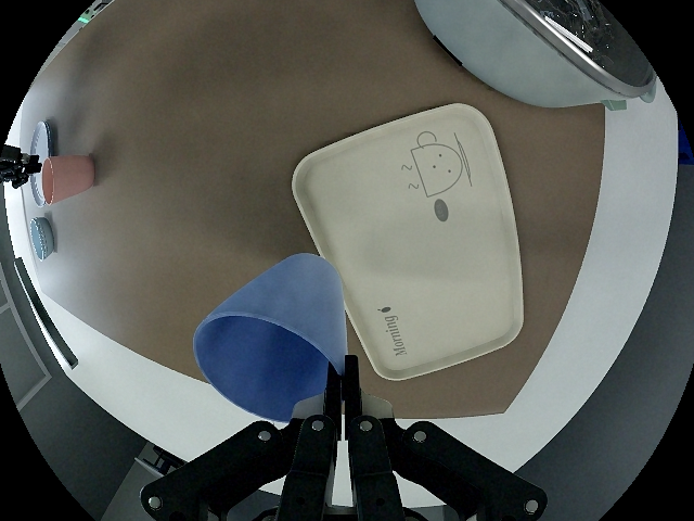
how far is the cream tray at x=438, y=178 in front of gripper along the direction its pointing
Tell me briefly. Something like 0.15 m.
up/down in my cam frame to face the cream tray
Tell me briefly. Should be up.
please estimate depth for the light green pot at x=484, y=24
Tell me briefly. The light green pot at x=484, y=24 sits about 0.10 m away.
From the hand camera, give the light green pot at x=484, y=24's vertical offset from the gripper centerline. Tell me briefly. Estimate: 0.21 m up.
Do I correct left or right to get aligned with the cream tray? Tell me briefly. Looks like right.
